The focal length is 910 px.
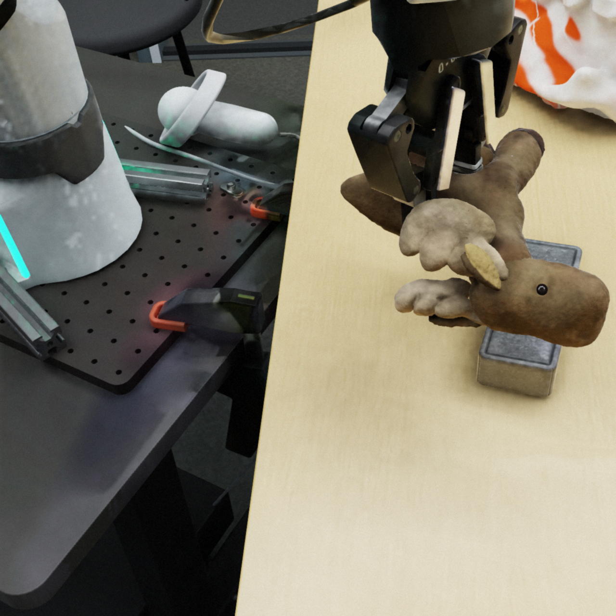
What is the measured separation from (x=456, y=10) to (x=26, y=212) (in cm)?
45.2

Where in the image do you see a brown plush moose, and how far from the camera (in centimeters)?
(481, 204), 53.3 centimeters

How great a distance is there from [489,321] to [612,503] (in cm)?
13.6

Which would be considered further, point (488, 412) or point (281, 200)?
point (281, 200)

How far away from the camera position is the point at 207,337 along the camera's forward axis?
30.19 inches

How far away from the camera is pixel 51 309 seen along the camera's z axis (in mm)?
784

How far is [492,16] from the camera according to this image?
1.455ft

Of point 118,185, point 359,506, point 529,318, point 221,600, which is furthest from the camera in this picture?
point 221,600

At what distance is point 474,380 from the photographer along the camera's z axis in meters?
0.611

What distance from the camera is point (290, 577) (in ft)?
1.705

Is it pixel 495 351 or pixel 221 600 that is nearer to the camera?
pixel 495 351

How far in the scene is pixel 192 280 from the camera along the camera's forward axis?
0.799 m

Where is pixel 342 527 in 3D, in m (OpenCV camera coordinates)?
(0.021, 0.131, 0.540)

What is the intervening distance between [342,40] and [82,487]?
1.756ft

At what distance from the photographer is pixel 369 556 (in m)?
0.525

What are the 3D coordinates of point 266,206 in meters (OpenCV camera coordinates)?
(-0.038, -0.094, 0.843)

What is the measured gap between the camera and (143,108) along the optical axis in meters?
1.024

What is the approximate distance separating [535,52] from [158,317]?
1.352ft

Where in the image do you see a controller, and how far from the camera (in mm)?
(193, 112), 884 mm
